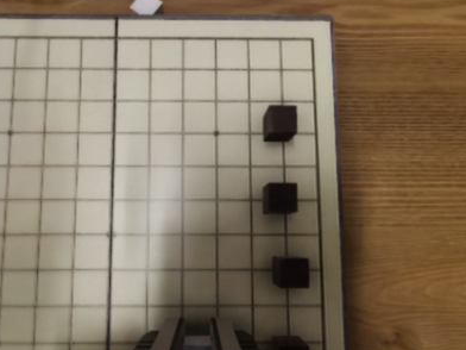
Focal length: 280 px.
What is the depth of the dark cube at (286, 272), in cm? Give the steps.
Real size ≈ 1.3 cm
Edge pixels: (272, 272), (308, 272)
Apparent size = 308 - 272 = 36 px
Depth = focal length · real size / apparent size = 280 · 1.3 / 36 = 10.1 cm
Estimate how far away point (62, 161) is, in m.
0.115
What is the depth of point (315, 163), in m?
0.116
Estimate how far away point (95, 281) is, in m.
0.111
